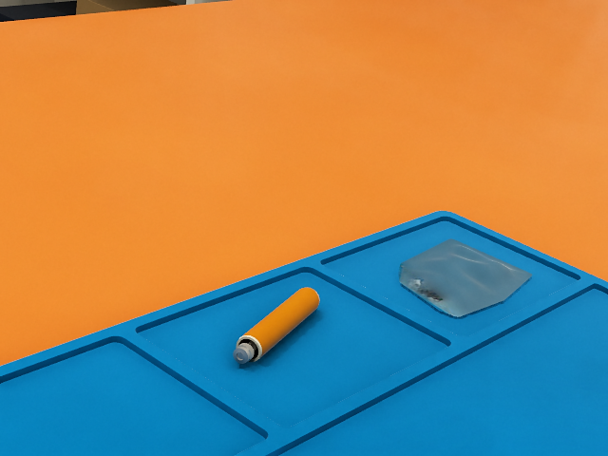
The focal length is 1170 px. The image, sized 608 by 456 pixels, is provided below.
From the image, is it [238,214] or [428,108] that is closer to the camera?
[238,214]

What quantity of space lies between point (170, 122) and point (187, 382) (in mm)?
225

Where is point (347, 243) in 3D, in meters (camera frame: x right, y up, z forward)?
(0.015, -0.006, 0.418)

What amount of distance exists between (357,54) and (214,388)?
39.6 cm

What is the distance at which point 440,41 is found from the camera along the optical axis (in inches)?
29.23

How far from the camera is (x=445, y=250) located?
1.396 feet

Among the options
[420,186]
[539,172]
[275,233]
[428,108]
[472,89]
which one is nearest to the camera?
[275,233]

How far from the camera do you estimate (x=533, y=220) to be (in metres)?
0.48

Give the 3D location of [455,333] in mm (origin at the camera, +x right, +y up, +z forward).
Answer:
(48, -34, 371)

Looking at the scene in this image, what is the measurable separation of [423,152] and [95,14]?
0.785 feet

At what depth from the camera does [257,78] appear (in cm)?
60.6

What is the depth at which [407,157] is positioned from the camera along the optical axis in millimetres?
528

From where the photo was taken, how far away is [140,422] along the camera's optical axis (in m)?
0.30

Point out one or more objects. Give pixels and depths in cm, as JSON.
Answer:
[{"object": "orange cylinder", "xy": [264, 340], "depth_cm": 33.4}, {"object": "translucent small bag", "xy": [433, 271], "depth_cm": 40.4}]

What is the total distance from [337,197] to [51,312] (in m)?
0.15

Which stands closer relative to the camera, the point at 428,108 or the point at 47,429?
the point at 47,429

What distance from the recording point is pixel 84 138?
488 mm

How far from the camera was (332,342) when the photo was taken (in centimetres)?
35.3
